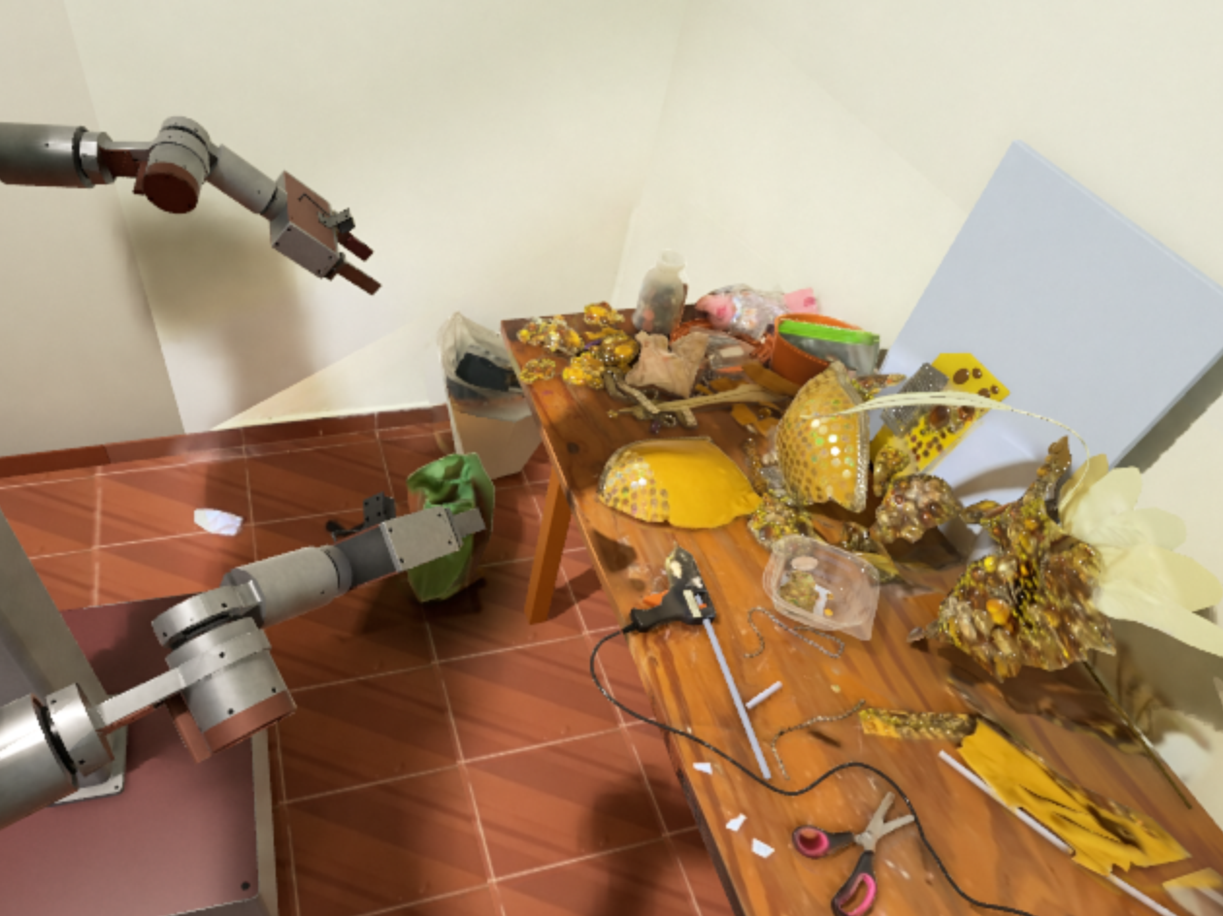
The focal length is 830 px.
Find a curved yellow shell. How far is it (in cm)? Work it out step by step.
Location: (697, 468)
Opposite edges: (598, 483), (749, 483)
Size in pixels = 749 - 598 = 151 px
Real size ≈ 21.7 cm
Distance from the camera = focal length * real size / size in pixels = 830 * 21.7 / 151 = 119.3 cm
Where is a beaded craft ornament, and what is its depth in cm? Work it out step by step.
Location: (1025, 612)
Opposite edges: (970, 655), (1088, 455)
Size in pixels = sqrt((1088 - 970)^2 + (655 - 455)^2) = 232 px
Real size ≈ 23.7 cm
Distance from the camera = focal length * real size / size in pixels = 830 * 23.7 / 232 = 84.8 cm
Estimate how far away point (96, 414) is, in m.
2.055
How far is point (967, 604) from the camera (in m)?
0.897
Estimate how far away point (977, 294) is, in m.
1.032
